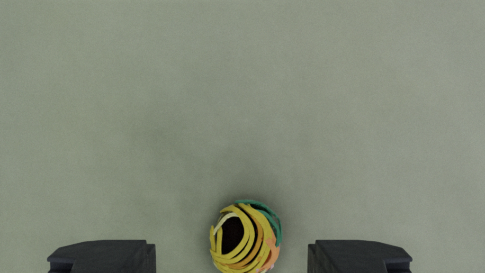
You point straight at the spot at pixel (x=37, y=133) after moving 10.4 cm left and 4.3 cm up.
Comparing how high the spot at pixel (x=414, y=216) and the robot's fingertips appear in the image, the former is higher.
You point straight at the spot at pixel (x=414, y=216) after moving 8.9 cm right and 0.5 cm up.
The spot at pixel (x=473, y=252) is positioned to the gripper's right.
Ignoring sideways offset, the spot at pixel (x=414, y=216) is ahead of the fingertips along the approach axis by 3.7 cm.
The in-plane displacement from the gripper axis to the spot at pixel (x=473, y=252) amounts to 11.6 cm right and 1.1 cm down.
